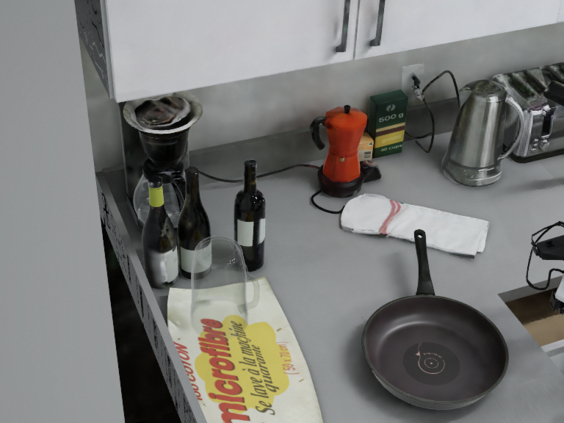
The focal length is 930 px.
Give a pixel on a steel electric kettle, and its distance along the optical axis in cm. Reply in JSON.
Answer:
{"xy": [477, 107], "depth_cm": 239.4}

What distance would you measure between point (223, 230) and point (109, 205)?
295 mm

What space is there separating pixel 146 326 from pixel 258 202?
378 millimetres

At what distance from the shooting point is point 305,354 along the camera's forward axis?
2.031 m

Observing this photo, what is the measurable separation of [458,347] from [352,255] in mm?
373

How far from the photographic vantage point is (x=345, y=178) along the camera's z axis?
7.983 ft

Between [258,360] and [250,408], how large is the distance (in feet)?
0.425

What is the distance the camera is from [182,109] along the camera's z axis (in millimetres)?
2127

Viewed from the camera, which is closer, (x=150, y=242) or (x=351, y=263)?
(x=150, y=242)

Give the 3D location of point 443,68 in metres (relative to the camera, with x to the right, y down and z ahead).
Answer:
(0.451, -0.400, 2.591)

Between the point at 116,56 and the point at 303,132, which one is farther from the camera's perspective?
the point at 303,132

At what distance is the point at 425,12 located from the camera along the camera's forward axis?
204.3cm

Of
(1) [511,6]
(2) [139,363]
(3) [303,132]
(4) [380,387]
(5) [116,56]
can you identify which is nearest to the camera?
(5) [116,56]

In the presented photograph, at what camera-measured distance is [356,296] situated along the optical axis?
217.7 centimetres

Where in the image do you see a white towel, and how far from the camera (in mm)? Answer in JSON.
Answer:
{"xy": [471, 233], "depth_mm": 2347}

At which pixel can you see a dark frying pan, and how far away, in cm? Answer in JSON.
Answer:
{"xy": [407, 337], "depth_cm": 207.4}

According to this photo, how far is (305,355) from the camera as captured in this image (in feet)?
6.653

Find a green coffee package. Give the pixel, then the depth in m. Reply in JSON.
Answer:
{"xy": [386, 124], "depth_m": 2.545}

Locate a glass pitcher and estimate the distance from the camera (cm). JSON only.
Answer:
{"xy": [213, 308], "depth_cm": 198.6}

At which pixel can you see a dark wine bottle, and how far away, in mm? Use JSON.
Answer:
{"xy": [191, 234], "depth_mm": 2114}

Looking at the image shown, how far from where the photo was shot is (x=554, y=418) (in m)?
1.915

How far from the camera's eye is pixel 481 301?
2.177m

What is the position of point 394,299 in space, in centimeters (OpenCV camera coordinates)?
(26.5, 20.6, 217.4)
